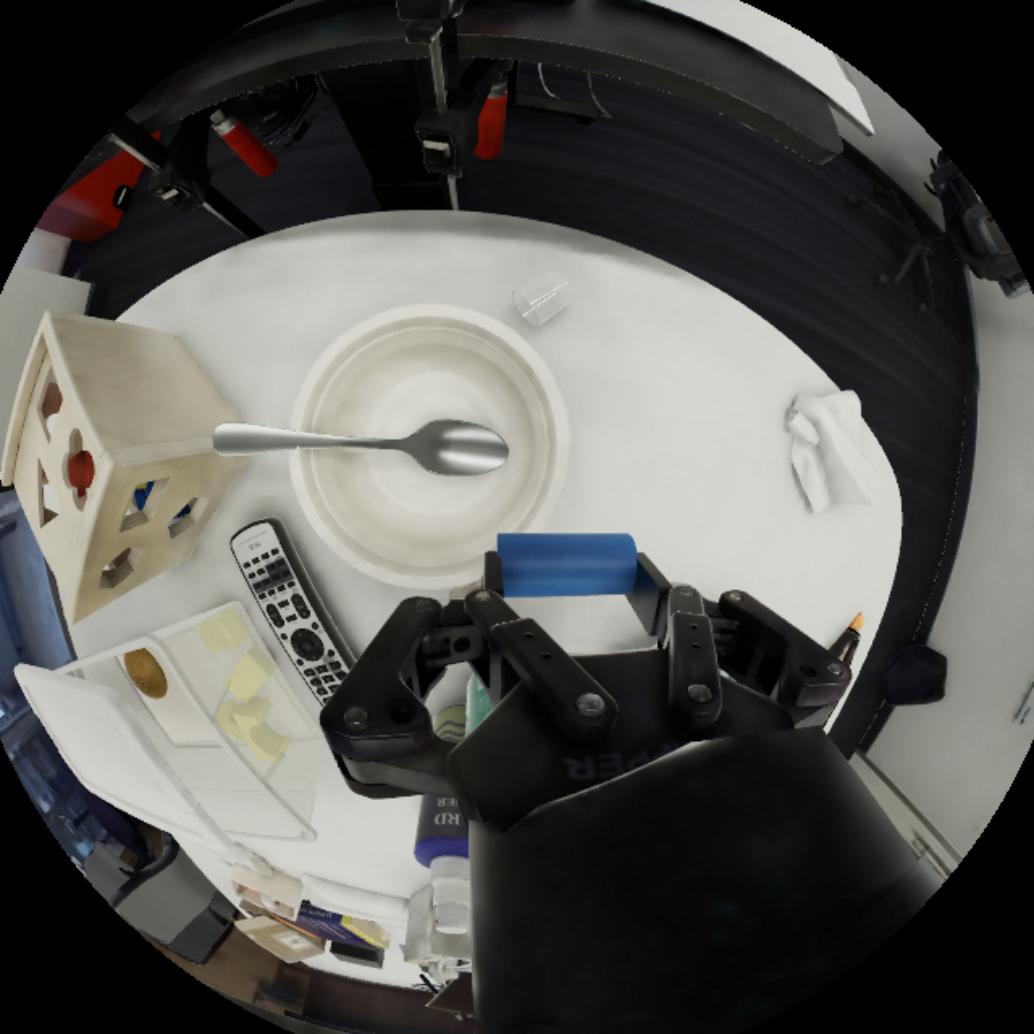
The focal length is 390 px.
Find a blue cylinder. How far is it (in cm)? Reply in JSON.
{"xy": [593, 561], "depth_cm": 15.8}
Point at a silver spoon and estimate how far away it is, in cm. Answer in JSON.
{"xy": [464, 451], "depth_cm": 24.3}
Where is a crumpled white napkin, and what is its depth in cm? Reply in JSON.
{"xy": [821, 466], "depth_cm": 26.9}
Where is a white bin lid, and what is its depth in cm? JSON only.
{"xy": [181, 797], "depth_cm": 17.6}
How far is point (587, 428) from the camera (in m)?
0.255
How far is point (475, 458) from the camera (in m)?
0.244
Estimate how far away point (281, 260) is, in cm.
21.0
